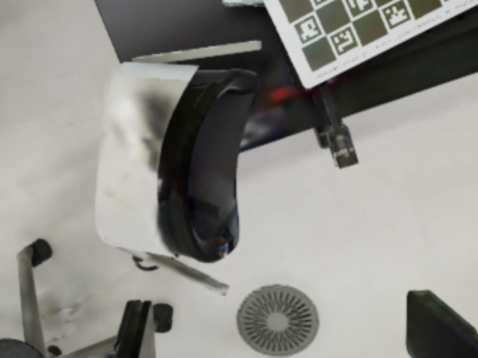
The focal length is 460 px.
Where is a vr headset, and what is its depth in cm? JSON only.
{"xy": [188, 110], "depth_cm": 34.3}
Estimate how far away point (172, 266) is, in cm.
39.2
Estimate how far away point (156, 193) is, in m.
0.353
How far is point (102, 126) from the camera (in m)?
0.355
